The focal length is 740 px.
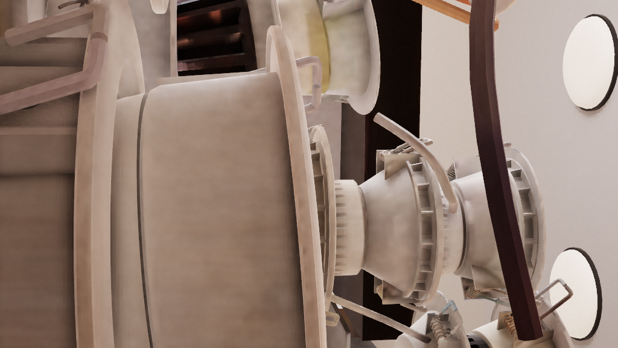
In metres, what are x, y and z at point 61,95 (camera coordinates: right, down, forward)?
(-0.036, -0.011, 0.106)

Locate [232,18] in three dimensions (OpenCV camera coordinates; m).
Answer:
(-0.037, -0.076, 0.359)

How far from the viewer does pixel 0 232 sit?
0.114 m

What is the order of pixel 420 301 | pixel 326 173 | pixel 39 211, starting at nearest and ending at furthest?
pixel 39 211, pixel 326 173, pixel 420 301

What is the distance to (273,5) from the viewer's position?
0.348 meters

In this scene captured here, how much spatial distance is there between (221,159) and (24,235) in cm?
3.3

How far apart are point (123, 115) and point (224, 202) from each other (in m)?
0.028

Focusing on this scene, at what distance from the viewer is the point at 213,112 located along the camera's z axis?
129 millimetres

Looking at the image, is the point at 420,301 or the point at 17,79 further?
the point at 420,301

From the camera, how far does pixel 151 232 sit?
0.387ft

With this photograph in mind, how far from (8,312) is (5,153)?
2.5 centimetres

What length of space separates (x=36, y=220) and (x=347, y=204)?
0.276m

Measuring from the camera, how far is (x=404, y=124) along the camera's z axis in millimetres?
607

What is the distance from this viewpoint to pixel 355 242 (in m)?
0.380

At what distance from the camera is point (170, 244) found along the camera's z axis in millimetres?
117

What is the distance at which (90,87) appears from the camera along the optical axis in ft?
0.347

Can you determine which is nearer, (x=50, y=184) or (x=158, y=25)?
(x=50, y=184)

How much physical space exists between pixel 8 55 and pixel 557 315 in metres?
0.354

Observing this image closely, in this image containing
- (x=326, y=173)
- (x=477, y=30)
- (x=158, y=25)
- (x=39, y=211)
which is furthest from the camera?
(x=326, y=173)

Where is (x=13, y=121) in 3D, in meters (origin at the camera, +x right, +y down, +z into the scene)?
(-0.046, -0.008, 0.115)

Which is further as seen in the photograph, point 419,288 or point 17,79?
point 419,288

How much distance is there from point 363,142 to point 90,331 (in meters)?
0.517

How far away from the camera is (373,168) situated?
0.608 meters
